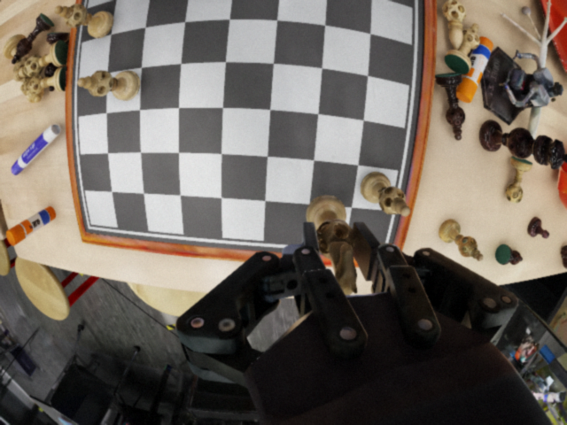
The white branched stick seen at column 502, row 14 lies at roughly 16.3 centimetres from the camera.
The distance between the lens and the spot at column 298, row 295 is 12.5 centimetres.
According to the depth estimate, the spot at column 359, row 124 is 20.6 centimetres from the camera.
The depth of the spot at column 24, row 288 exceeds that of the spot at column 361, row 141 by 49.5 centimetres.
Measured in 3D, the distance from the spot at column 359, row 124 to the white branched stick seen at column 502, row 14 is 25.4 centimetres.
